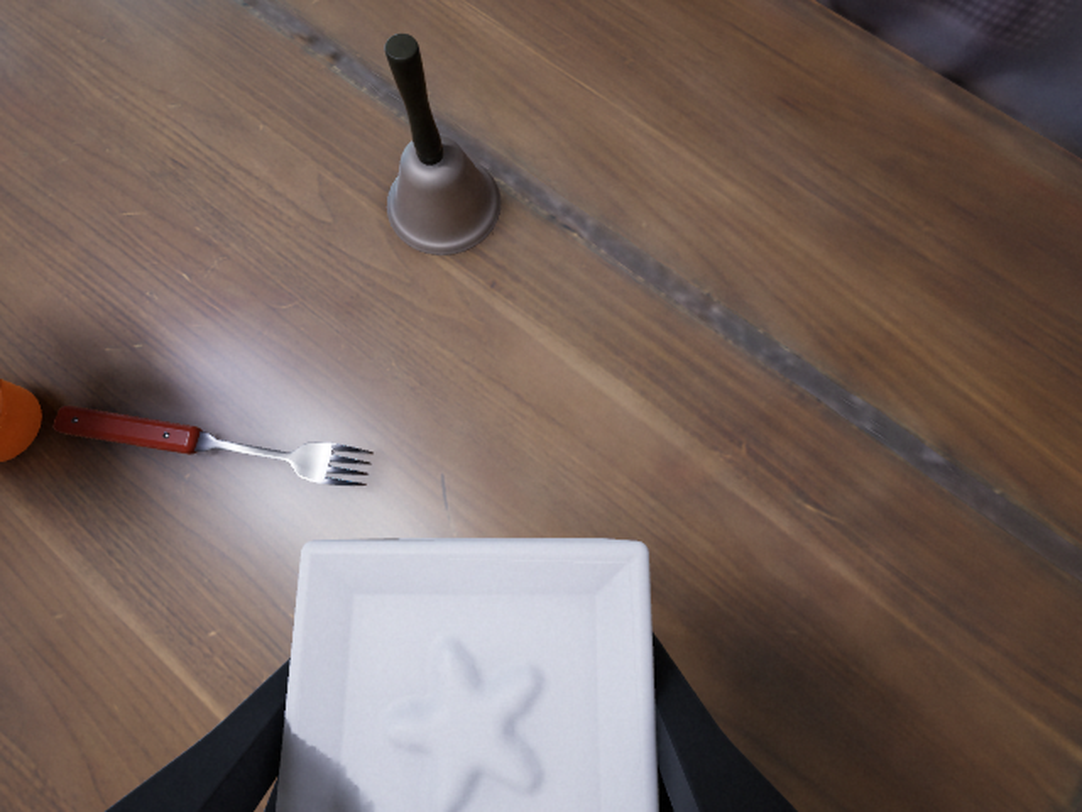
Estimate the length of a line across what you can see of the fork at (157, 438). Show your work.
True span ≈ 16.3 cm
Edge pixels: (54, 424), (327, 463)
Span in pixels = sqrt((327 - 54)^2 + (463 - 424)^2) = 276 px
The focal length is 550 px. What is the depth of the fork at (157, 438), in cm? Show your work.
Distance from the camera = focal length * true span / span in pixels = 550 * 16.3 / 276 = 32.5 cm
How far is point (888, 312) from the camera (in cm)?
36.1
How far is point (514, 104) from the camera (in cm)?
39.7
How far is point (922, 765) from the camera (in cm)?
29.8
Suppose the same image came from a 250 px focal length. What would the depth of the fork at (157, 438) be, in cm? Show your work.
Distance from the camera = focal length * true span / span in pixels = 250 * 16.3 / 276 = 14.8 cm
